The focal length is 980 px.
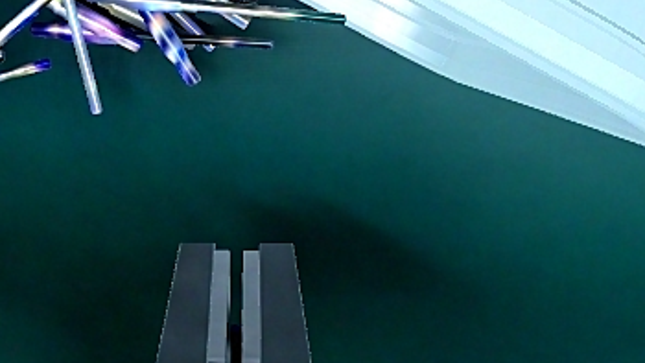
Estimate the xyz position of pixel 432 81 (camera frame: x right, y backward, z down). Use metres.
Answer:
(0.024, -0.217, -0.022)

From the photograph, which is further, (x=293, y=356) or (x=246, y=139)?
(x=246, y=139)

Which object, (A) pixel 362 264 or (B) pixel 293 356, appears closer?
(B) pixel 293 356

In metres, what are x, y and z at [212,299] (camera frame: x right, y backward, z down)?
(-0.019, -0.172, 0.021)

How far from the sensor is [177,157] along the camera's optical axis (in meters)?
0.221

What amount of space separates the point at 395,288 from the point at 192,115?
0.065 meters

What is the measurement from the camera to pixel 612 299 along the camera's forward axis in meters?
0.243

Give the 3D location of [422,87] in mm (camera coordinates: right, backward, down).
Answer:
(22, -217, -20)

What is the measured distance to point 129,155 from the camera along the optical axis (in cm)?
22.0

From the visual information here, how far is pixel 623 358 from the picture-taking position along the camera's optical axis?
251 mm

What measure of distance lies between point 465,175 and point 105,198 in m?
0.083

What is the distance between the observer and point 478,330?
9.64 inches

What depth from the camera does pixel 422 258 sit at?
0.235 metres

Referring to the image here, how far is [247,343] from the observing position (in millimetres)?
161

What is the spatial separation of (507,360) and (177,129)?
0.334ft

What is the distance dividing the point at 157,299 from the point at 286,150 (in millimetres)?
50

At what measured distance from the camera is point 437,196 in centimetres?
22.9

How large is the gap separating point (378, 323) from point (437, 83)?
0.063 m

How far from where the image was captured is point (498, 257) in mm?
236
